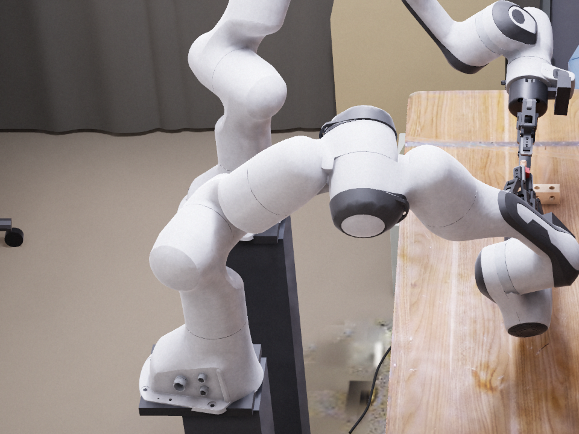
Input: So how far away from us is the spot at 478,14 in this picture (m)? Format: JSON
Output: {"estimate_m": 3.06}
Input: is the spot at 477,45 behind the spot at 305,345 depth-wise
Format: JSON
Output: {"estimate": false}
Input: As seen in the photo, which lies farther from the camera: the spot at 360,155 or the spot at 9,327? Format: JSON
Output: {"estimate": "spot at 9,327"}
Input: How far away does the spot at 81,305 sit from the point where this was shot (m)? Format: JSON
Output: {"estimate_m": 4.45}
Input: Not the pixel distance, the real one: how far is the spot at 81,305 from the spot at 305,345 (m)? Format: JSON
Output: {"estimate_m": 0.67}
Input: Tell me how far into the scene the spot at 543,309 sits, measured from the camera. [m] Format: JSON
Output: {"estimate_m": 2.72}
